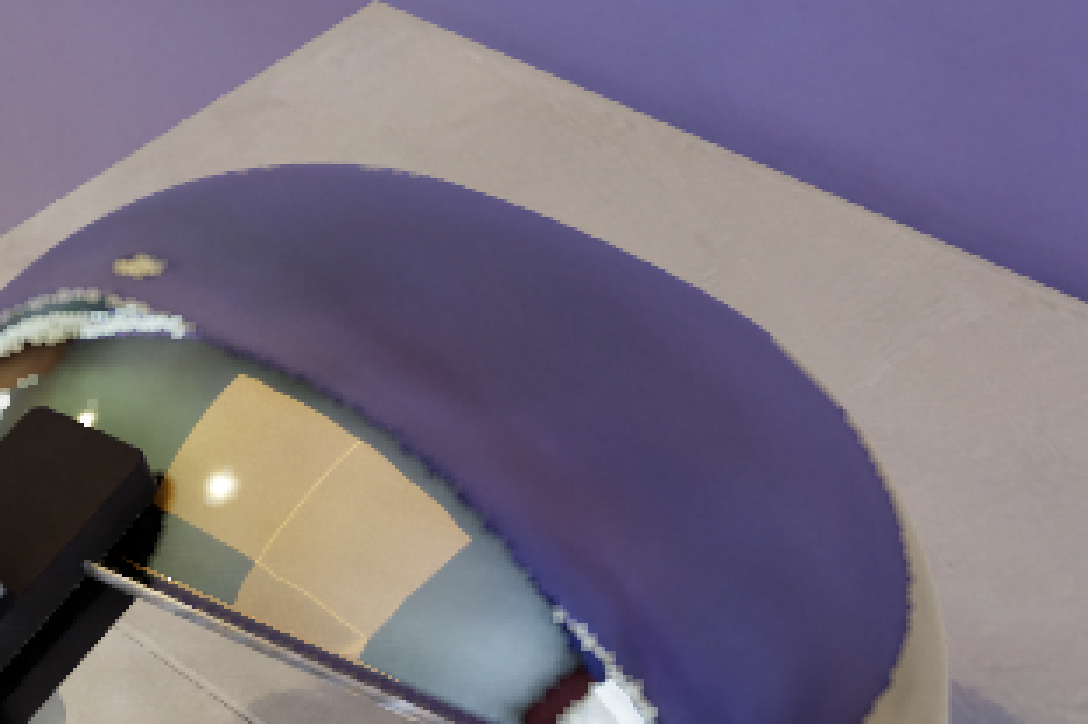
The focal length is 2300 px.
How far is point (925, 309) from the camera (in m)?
0.569
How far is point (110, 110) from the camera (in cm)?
85.6
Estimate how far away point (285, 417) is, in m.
0.308
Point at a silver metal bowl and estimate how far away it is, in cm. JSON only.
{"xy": [400, 484], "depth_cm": 30.4}
